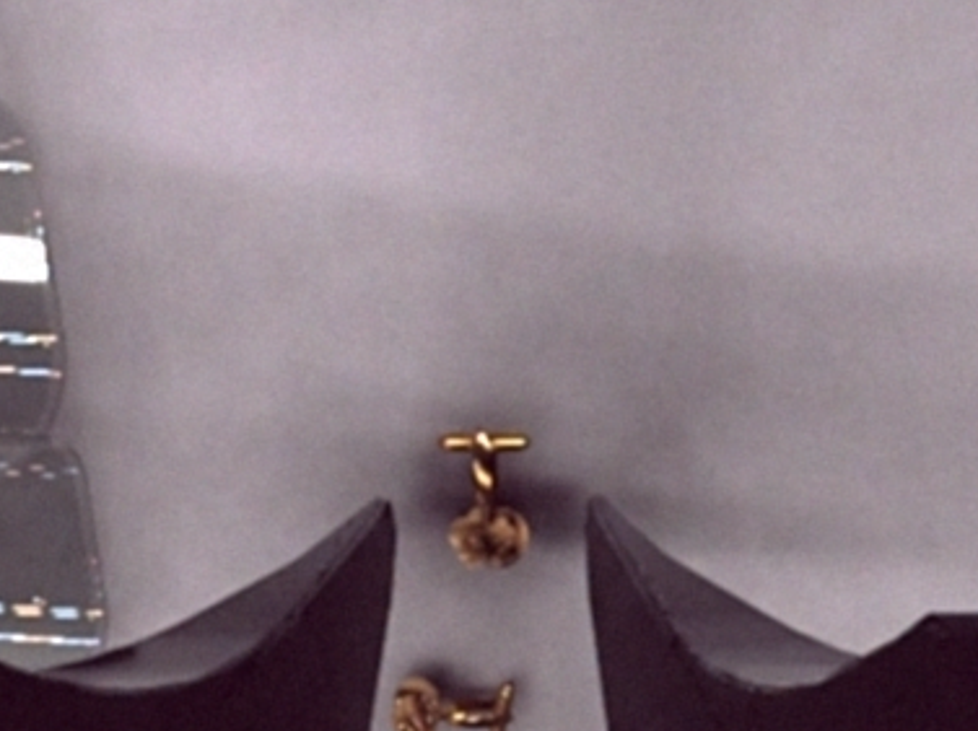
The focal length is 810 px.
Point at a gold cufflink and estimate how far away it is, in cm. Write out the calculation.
Location: (489, 524)
Edges: (485, 427), (485, 565)
Span in the image = 565 − 427 = 138 px
Actual span ≈ 2.5 cm
Depth = focal length × actual span ÷ span in the image = 810 × 2.5 ÷ 138 = 14.7 cm
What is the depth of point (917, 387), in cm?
14.8
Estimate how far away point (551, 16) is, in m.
0.124
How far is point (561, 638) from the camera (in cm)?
17.3
